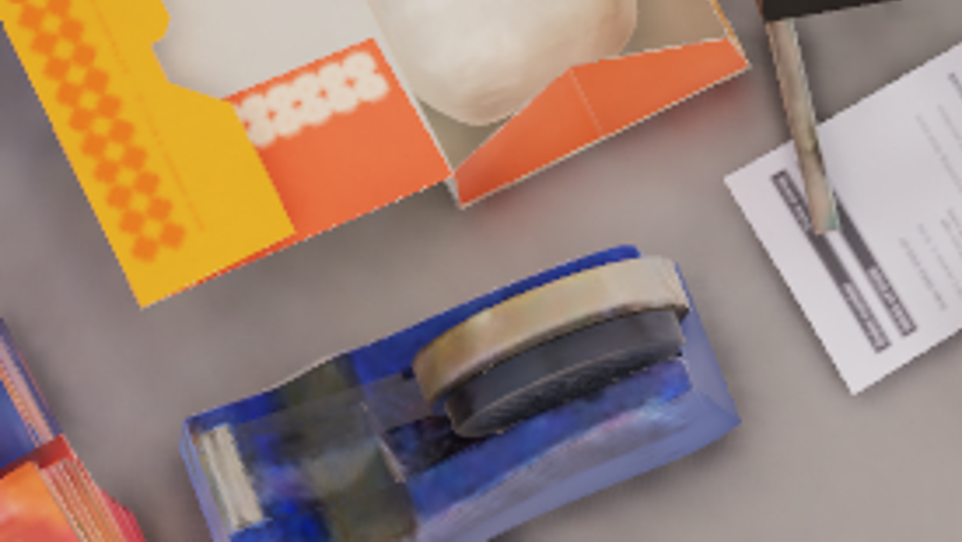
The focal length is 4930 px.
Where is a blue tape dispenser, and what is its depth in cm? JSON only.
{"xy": [386, 435], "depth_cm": 151.3}
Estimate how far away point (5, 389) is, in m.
1.460
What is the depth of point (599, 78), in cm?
152.8
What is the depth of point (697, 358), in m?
1.503
